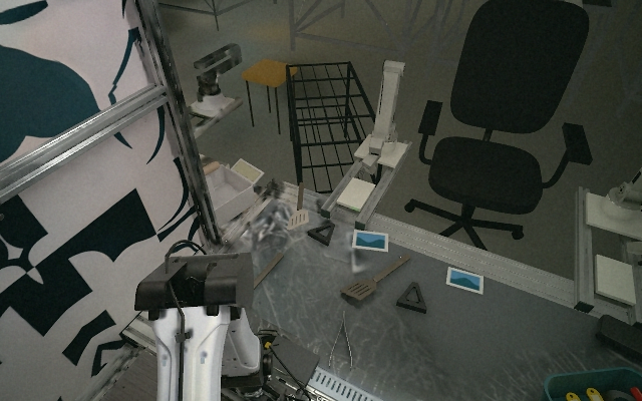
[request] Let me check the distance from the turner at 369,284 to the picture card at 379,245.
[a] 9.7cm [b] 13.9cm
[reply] [b] 13.9cm
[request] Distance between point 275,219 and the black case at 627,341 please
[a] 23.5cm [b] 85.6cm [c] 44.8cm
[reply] [b] 85.6cm
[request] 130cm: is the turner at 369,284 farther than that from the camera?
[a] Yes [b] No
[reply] [b] No
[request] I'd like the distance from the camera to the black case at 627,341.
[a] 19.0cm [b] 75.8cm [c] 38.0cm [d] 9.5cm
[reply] [b] 75.8cm
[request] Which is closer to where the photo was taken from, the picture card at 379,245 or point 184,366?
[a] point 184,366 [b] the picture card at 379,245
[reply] [a] point 184,366
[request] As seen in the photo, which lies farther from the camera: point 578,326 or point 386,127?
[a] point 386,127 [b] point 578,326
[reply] [a] point 386,127
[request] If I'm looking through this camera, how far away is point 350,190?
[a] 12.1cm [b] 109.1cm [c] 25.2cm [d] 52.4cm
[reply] [b] 109.1cm
